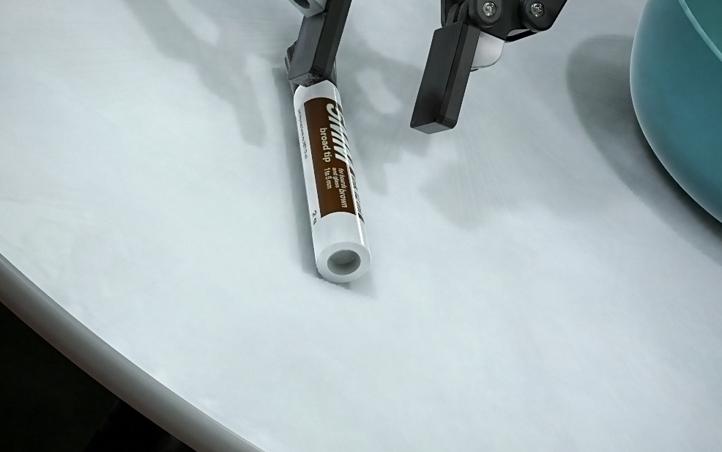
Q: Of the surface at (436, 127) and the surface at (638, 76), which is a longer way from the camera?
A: the surface at (638, 76)
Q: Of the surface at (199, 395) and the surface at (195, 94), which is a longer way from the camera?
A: the surface at (195, 94)
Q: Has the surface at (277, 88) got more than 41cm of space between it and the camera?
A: yes
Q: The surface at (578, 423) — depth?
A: 66.4cm
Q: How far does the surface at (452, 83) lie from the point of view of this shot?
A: 68.7cm
